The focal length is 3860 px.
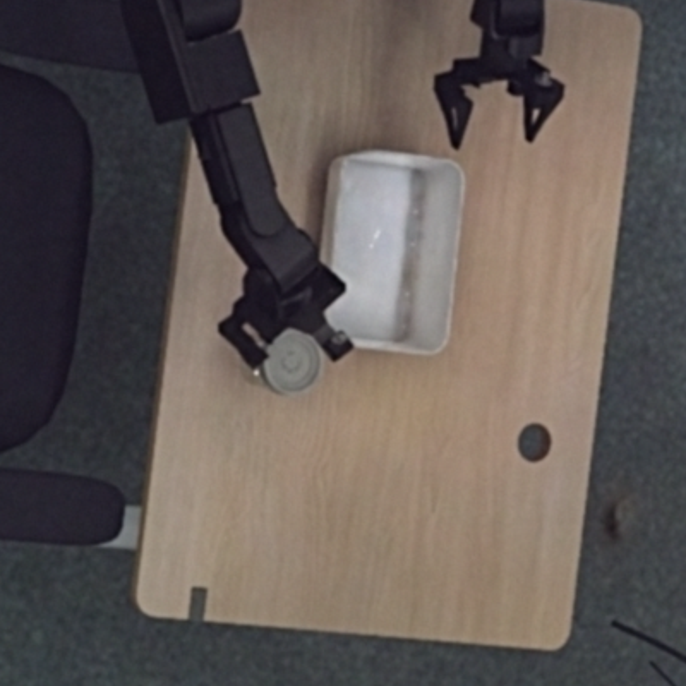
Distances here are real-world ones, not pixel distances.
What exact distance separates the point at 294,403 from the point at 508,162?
41.3 centimetres

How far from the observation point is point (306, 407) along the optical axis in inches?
182.54

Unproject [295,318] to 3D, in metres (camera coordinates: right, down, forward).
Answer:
(-0.054, -0.028, 4.393)

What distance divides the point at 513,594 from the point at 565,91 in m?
0.626

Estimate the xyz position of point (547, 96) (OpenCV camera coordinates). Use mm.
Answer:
(239, -287, 4489)

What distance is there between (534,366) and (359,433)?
25.6cm

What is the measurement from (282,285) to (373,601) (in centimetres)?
54.5

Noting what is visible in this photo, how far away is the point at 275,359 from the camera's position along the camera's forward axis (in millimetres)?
4526

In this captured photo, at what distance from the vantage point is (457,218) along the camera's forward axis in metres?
4.620

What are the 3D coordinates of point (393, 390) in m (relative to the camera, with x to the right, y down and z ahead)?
(0.061, 0.057, 4.691)

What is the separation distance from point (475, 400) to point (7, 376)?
577mm

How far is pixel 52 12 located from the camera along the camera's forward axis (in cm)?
449.3

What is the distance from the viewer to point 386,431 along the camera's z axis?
15.385 ft

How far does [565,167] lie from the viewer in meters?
4.788

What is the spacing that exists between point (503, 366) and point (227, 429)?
15.11 inches

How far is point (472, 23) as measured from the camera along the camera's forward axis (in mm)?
4717

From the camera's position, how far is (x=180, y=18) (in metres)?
4.249

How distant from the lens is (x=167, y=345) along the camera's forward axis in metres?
4.548
